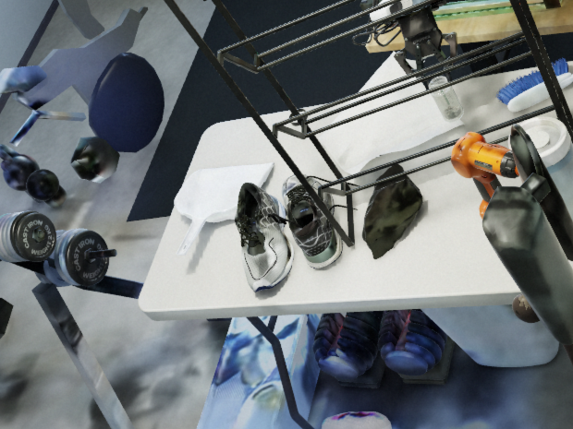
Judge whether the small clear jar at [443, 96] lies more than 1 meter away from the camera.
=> Yes
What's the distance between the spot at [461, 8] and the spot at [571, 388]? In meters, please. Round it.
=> 1.1 meters
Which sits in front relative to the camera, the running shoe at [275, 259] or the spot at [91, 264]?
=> The running shoe at [275, 259]
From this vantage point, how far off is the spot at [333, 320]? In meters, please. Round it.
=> 2.8 meters
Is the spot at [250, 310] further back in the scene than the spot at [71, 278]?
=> No
